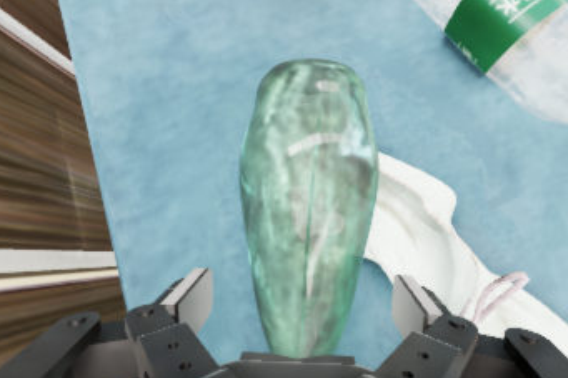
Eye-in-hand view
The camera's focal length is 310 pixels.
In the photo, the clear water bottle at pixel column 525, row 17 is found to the right of the gripper.
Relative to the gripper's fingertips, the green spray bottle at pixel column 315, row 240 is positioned 0.7cm to the right, 1.5cm up and 2.5cm forward.
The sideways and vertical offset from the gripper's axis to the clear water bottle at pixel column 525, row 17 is 16.2cm to the right and 16.2cm up.
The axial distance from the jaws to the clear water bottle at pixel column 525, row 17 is 10.6cm.
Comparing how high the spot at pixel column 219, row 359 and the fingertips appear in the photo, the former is lower.
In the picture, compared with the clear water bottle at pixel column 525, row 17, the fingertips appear lower.
